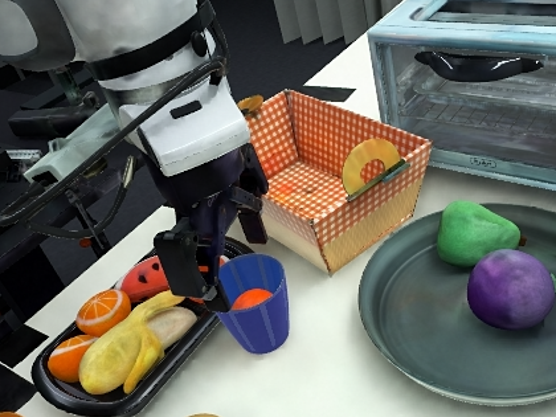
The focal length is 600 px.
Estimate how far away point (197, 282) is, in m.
0.47
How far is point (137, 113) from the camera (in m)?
0.40
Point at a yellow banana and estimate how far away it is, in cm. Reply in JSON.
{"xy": [137, 359], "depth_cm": 56.3}
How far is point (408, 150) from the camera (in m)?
0.69
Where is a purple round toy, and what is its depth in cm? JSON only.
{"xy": [518, 290], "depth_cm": 51.3}
